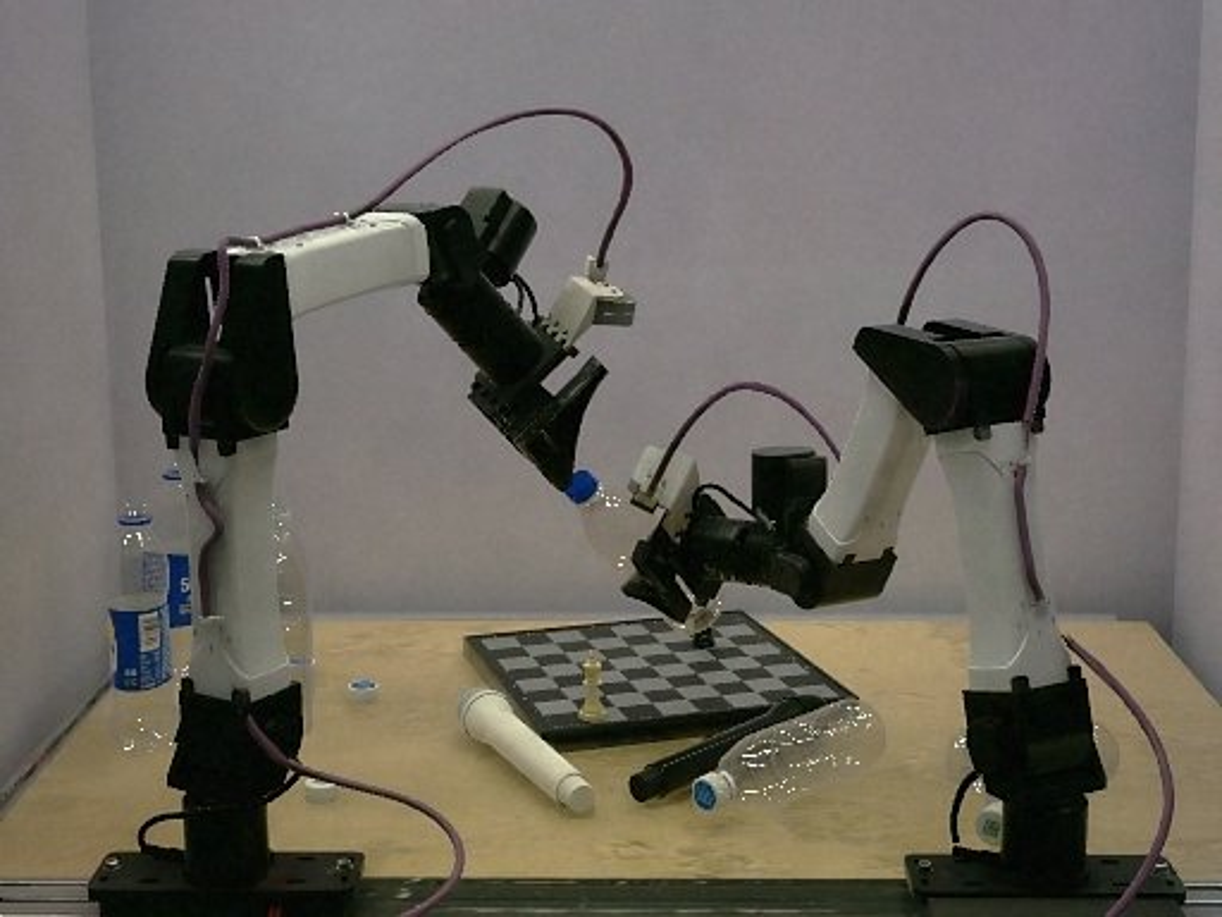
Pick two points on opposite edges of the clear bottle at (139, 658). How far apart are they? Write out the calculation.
Actual size ≈ 23.2 cm
Edges: (130, 501), (146, 754)
Size in pixels = √((146 − 130)² + (754 − 501)²) = 254 px
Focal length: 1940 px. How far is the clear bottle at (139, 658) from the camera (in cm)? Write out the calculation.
Depth = focal length × actual size / size in pixels = 1940 × 23.2 / 254 = 177.2 cm
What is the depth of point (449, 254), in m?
1.545
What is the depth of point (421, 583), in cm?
223.5
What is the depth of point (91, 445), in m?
2.127
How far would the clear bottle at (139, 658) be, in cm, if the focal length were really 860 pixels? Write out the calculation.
Depth = focal length × actual size / size in pixels = 860 × 23.2 / 254 = 78.6 cm
